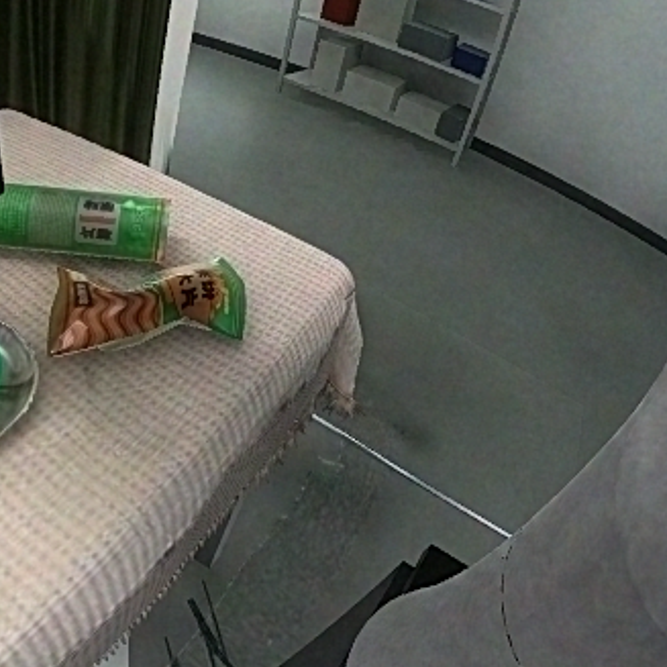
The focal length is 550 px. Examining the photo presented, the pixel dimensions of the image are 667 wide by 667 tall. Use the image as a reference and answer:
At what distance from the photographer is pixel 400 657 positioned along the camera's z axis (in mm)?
257

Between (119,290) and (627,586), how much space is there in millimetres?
383

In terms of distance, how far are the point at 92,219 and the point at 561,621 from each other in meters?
0.463

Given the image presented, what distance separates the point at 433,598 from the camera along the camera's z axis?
0.272 metres

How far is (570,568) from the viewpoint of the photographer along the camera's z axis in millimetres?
171

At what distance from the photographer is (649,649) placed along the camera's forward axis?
0.138 m

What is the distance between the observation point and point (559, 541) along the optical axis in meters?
0.183

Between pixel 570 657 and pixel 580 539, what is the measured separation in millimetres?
44

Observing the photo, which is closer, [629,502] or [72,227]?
[629,502]

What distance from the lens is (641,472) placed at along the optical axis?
6.20 inches

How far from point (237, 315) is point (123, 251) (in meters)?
0.125

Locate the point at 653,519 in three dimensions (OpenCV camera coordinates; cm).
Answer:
(10.1, 5.7, 14.6)

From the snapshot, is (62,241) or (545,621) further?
(62,241)

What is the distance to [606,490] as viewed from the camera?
16.8cm

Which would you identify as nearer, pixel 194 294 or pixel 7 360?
pixel 7 360

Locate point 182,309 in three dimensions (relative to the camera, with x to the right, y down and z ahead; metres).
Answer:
(-0.124, -0.020, 0.440)

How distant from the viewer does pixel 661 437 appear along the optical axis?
0.160m
